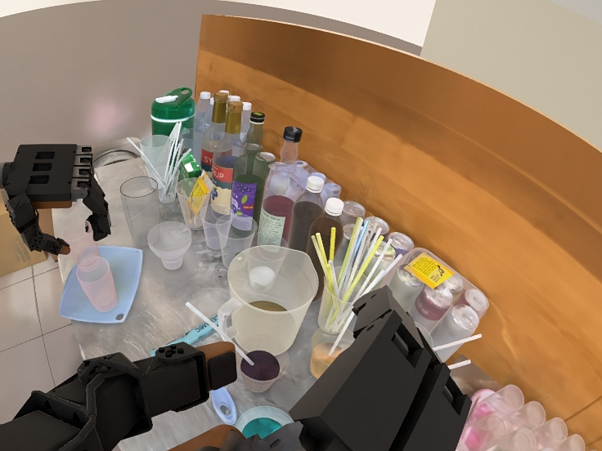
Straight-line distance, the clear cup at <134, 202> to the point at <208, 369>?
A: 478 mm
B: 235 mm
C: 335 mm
A
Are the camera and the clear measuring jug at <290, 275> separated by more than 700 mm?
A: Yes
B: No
B
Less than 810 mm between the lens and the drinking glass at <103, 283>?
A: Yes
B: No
A
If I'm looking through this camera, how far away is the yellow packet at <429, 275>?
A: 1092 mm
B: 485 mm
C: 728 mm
B
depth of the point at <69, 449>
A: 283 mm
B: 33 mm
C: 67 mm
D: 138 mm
C
